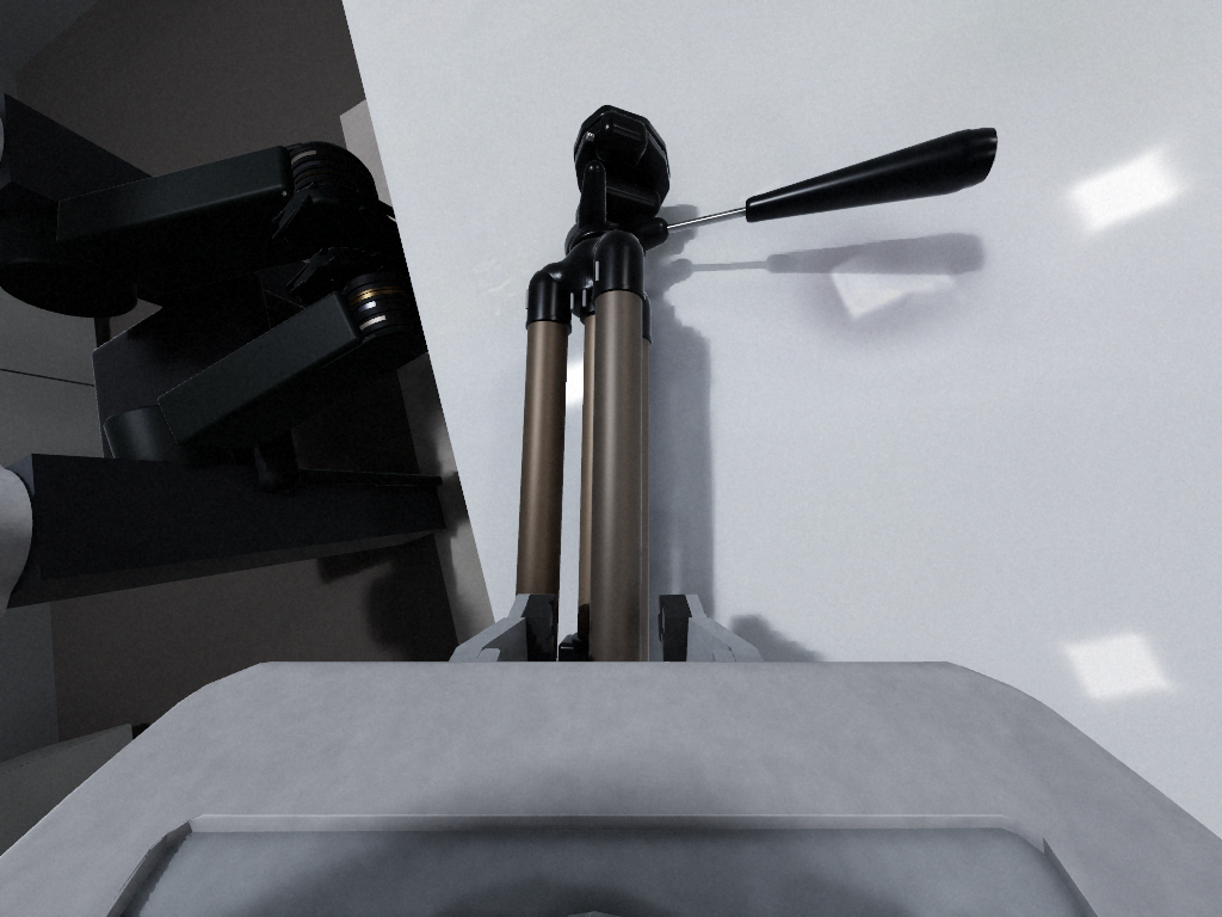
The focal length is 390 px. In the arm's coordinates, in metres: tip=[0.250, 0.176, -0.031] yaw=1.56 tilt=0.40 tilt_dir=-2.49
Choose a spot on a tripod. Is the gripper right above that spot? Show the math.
Tripod: at (949, 165)
Going straight down, the gripper lands at: (615, 599)
Offset right in the image ~ 0.134 m
Offset up in the image ~ 0.174 m
Image right, in the arm's axes = (cos(yaw), sin(yaw)) = (cos(1.56), sin(1.56)) = (0.011, 1.000)
Image up, in the arm's axes = (-sin(yaw), cos(yaw)) = (-1.000, 0.011)
Move = offset right * image right + offset up * image up = 0.134 * (0.011, 1.000) + 0.174 * (-1.000, 0.011) = (-0.173, 0.136) m
Goal = tip + move = (0.250, 0.176) + (-0.173, 0.136) = (0.077, 0.312) m
Length of the move = sqrt((-0.173)**2 + 0.136**2) = 0.220 m
Lined up (within 0.02 m)? 0.220 >= 0.02, so no
